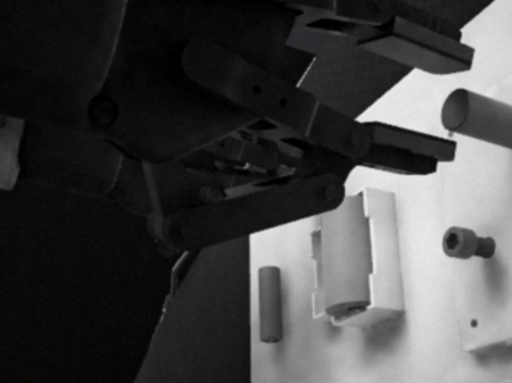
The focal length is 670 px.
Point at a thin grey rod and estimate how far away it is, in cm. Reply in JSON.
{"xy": [272, 329], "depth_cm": 44.0}
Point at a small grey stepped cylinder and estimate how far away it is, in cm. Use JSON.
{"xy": [482, 247], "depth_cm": 27.6}
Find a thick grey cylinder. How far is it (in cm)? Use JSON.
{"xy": [342, 290], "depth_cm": 33.3}
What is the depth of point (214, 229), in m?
0.20
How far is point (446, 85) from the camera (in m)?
0.34
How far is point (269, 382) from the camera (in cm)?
45.5
